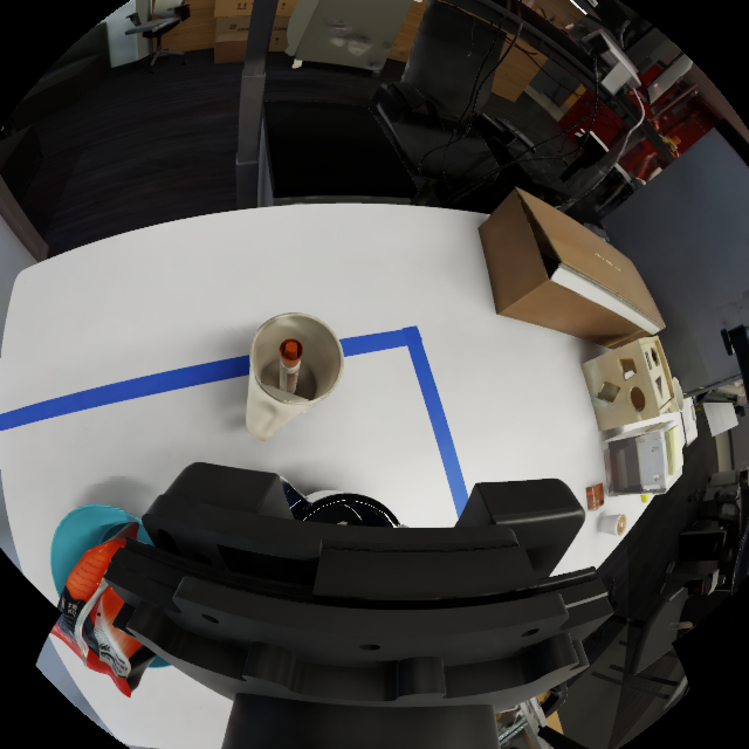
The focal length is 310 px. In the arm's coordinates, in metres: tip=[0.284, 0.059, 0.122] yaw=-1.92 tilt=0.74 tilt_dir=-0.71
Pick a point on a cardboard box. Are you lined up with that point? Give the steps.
Cardboard box: at (524, 245)
Spot straight below the gripper: (325, 499)
Offset right in the picture ≈ 0.253 m
Offset up in the picture ≈ 0.358 m
Picture right, in the arm's axes = (cos(yaw), sin(yaw)) = (cos(-1.92), sin(-1.92)) = (-0.342, -0.940)
Picture up, in the arm's axes = (-sin(yaw), cos(yaw)) = (0.940, -0.342)
Move = offset right × picture right + offset up × picture up = 0.253 × (-0.342, -0.940) + 0.358 × (0.940, -0.342) = (0.250, -0.360) m
New position = tip + move = (0.284, 0.059) + (0.250, -0.360) = (0.534, -0.301) m
Distance to move = √(0.250² + (-0.360)²) = 0.438 m
Lined up (within 0.02 m)? 0.438 ≥ 0.02, so no
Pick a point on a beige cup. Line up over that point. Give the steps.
Beige cup: at (310, 332)
Spot straight below the gripper: (325, 499)
Offset right in the picture ≈ -0.036 m
Offset up in the picture ≈ 0.153 m
Picture right, in the arm's axes = (cos(yaw), sin(yaw)) = (cos(-1.92), sin(-1.92)) = (-0.342, -0.940)
Picture up, in the arm's axes = (-sin(yaw), cos(yaw)) = (0.940, -0.342)
Move = offset right × picture right + offset up × picture up = -0.036 × (-0.342, -0.940) + 0.153 × (0.940, -0.342) = (0.156, -0.018) m
New position = tip + move = (0.284, 0.059) + (0.156, -0.018) = (0.440, 0.041) m
Distance to move = √(0.156² + (-0.018)²) = 0.157 m
Lined up before the move (within 0.02 m)? 0.157 ≥ 0.02, so no
